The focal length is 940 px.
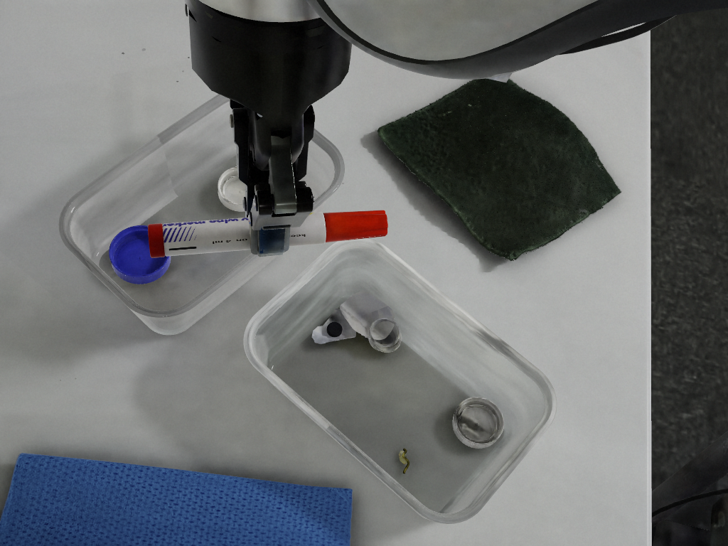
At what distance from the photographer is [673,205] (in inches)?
72.35

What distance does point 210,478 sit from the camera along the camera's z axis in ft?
1.81

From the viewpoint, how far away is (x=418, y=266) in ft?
2.15

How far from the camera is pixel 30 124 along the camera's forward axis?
0.68m

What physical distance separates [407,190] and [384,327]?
0.389 feet

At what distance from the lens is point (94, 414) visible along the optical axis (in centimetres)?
57.9

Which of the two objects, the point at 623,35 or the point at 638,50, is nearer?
the point at 623,35

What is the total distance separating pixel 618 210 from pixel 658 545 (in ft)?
2.97

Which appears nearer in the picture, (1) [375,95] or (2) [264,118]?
(2) [264,118]

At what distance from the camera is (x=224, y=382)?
59.8 centimetres

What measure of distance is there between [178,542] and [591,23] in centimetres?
39.1

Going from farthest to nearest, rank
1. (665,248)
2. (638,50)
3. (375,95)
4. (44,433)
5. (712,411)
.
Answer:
(665,248) > (712,411) > (638,50) > (375,95) > (44,433)

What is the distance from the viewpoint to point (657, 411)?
5.300 feet

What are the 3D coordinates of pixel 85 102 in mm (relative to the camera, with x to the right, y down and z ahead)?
(-205, -125, 695)

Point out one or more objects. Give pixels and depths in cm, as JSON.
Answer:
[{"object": "dry wipe marker", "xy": [234, 238], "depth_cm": 52.7}, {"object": "dark green cloth", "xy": [507, 161], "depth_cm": 68.3}, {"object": "clear cap", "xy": [470, 415], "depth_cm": 60.1}]

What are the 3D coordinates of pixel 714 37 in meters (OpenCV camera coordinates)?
(0.773, -0.519, 2.080)

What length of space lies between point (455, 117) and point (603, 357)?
211mm

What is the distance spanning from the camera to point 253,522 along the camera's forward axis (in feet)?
1.76
